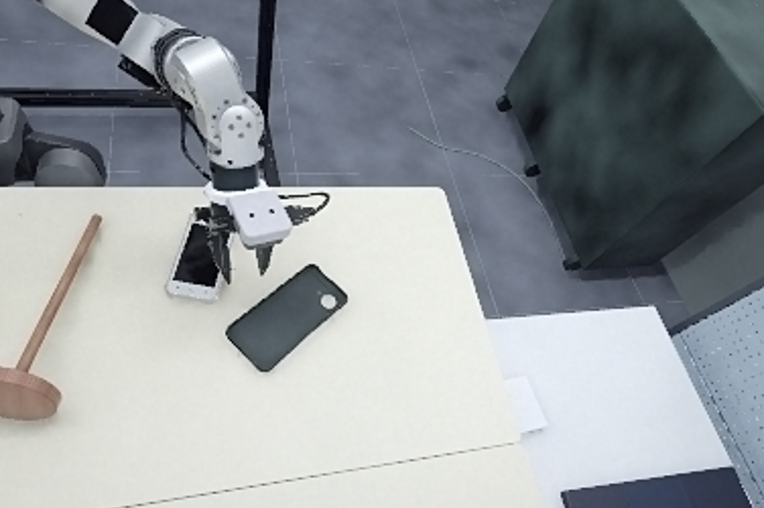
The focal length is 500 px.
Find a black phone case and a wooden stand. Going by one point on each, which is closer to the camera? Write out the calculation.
Black phone case: at (305, 311), depth ≈ 64.1 cm
Wooden stand: at (21, 401), depth ≈ 47.6 cm
Comparison: 47.6 < 64.1
Closer to the camera: wooden stand
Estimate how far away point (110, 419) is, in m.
0.53
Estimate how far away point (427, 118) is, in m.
2.08
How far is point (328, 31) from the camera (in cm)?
221.9
